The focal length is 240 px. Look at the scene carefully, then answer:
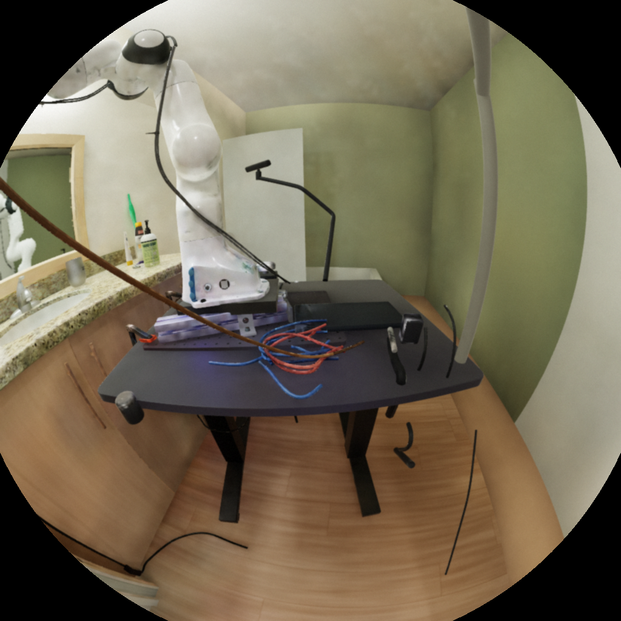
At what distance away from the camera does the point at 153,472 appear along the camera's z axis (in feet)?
1.862

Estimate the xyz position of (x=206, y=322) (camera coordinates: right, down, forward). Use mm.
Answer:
(-89, 11, 188)

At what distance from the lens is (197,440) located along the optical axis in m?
0.881

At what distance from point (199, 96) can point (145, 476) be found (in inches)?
43.72

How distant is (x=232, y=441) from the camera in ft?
2.472

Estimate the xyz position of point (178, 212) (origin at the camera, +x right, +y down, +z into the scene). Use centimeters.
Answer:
(-28.7, -21.3, 42.6)

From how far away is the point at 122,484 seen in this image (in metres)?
0.411

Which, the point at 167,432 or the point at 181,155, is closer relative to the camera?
the point at 181,155

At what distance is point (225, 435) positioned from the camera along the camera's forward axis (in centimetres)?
73.5

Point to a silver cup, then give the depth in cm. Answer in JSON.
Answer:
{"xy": [76, 275], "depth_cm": 57.3}

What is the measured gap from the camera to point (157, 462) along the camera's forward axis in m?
0.600

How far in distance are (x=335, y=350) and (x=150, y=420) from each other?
711 millimetres

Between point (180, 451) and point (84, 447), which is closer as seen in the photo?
point (84, 447)

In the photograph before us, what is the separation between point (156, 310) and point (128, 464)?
0.532 meters

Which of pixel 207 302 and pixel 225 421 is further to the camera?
pixel 225 421

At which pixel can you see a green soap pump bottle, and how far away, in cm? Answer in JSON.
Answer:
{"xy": [151, 253], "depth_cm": 73.1}

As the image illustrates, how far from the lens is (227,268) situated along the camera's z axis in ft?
1.567

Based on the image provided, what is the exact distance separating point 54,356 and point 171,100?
2.040 ft

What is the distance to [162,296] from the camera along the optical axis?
144mm
